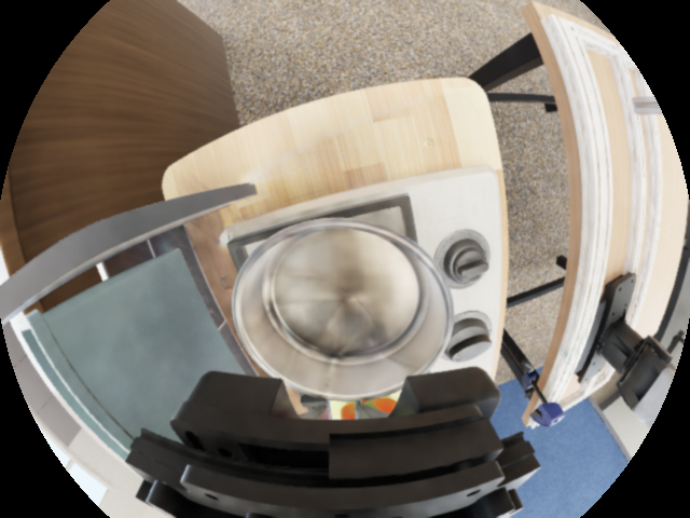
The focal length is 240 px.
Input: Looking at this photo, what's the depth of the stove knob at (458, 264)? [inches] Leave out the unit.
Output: 6.2
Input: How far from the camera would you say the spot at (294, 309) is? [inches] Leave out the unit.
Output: 5.1
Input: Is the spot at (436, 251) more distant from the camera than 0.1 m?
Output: Yes.
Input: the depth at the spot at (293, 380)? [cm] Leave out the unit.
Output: 11.5
